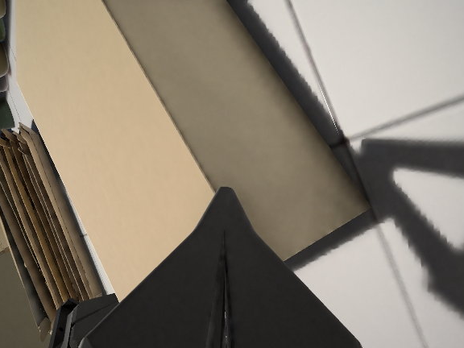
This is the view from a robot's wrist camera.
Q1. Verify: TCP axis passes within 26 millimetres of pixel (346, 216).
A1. no

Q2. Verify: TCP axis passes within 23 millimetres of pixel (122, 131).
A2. no

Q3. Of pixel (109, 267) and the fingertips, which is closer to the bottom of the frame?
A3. pixel (109, 267)

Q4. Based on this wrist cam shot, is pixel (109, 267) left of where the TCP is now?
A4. yes

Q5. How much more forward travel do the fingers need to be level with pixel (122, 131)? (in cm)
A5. 5.2 centimetres

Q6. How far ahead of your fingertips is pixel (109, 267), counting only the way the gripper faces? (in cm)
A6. 6.1 centimetres

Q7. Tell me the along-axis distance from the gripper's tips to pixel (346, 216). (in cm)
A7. 1.3 centimetres

